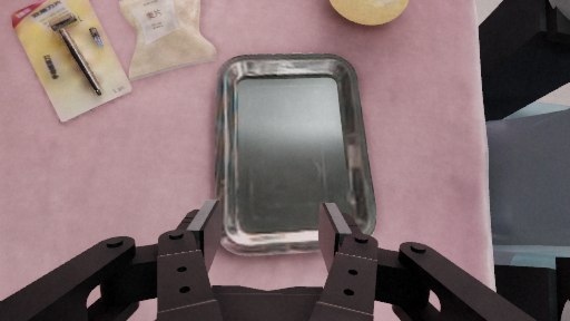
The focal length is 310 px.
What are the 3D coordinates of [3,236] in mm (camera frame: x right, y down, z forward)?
(-315, 86, 346)

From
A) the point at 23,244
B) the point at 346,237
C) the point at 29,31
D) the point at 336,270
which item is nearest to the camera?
the point at 336,270

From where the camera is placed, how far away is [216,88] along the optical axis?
1.302 feet

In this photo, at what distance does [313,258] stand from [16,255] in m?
0.332

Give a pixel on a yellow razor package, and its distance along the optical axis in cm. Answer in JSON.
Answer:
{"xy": [66, 35], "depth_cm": 40.8}

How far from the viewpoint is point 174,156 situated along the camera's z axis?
38.6cm

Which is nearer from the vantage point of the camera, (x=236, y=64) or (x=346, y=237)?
(x=346, y=237)

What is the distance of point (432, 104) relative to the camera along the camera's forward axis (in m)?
0.432

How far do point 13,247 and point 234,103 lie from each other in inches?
11.75

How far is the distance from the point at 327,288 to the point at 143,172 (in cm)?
35.5

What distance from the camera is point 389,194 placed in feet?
1.283

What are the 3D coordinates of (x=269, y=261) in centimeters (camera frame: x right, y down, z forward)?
(-1.7, 11.7, 35.9)

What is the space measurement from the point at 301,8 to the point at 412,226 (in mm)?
347

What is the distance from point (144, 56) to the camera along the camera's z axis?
410 mm

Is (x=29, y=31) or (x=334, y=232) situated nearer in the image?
(x=334, y=232)

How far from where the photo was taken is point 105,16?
1.431 ft

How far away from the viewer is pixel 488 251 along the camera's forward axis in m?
0.376

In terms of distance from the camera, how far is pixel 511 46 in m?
0.545
